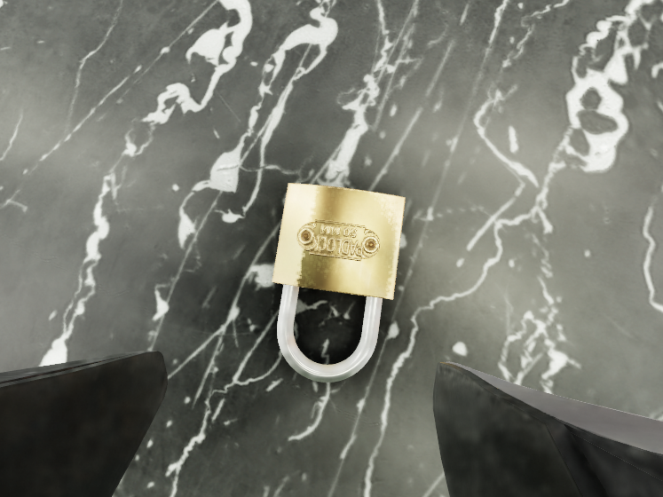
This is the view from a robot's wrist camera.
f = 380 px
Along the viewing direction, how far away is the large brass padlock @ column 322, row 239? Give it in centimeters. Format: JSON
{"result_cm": 14.4}
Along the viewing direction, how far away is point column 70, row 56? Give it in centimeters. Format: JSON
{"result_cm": 18.1}
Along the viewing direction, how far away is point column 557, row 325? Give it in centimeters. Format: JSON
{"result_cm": 14.7}
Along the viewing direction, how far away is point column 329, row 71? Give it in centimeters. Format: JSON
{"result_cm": 16.5}
